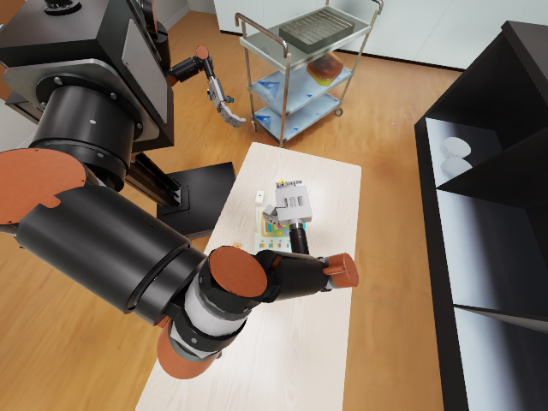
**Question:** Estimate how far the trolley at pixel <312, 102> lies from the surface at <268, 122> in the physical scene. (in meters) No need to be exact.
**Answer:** 0.61 m

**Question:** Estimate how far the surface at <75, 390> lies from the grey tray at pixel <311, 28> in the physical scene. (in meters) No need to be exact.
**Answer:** 2.98 m

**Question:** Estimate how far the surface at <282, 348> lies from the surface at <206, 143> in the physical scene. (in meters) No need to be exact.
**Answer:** 1.94 m

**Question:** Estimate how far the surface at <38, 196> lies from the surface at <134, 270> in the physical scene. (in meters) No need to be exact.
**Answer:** 0.18 m

